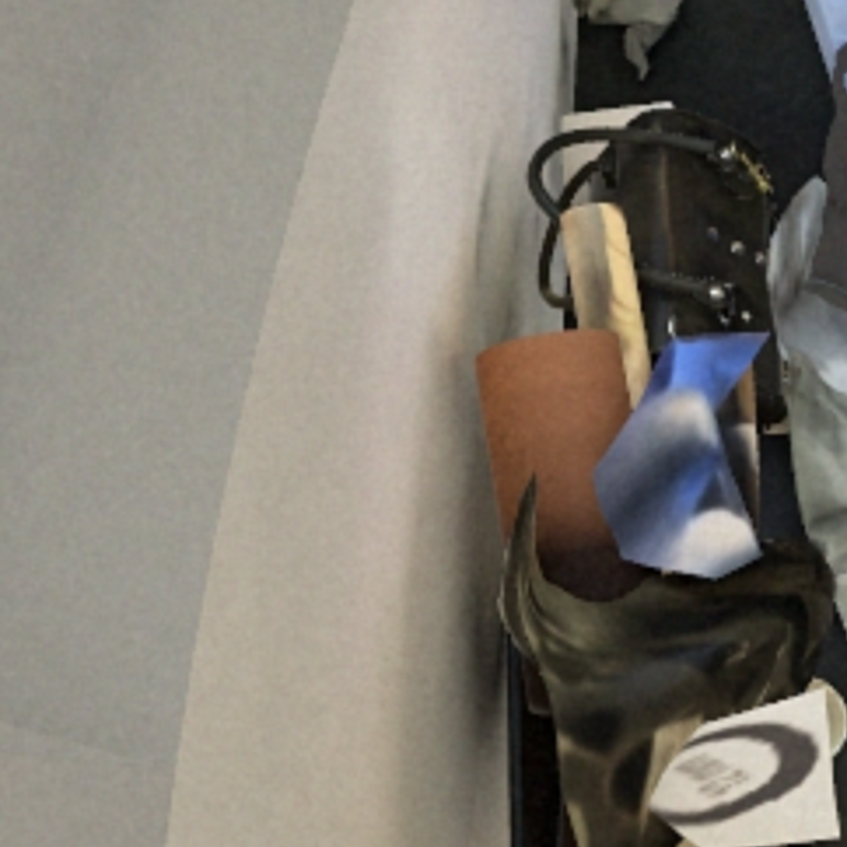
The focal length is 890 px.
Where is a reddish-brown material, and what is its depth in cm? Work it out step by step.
Pixel: (586, 400)
Edges: (542, 333), (589, 601)
Size in the image = sqrt((589 - 542)^2 + (601 - 333)^2) = 272 px
Real size: about 18.4 cm
Distance from the camera = focal length * real size / size in the image = 890 * 18.4 / 272 = 60.2 cm
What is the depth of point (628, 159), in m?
0.775
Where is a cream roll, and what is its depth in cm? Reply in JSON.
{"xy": [586, 239], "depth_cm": 63.6}
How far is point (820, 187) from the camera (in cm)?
88.7
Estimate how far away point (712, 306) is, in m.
0.682
